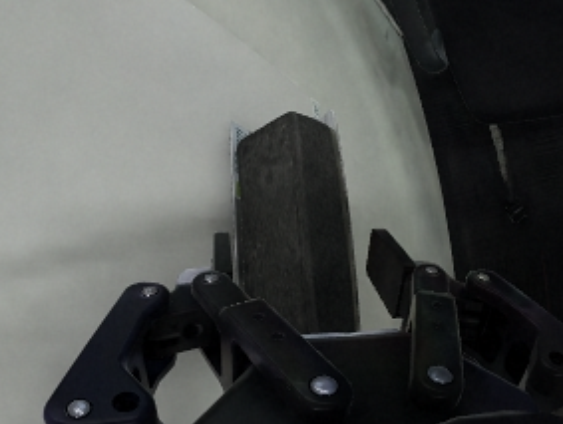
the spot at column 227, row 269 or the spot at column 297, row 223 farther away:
spot at column 297, row 223
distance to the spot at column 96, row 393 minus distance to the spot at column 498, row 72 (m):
-0.592
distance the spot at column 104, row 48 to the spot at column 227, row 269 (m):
0.127
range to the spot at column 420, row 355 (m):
0.083
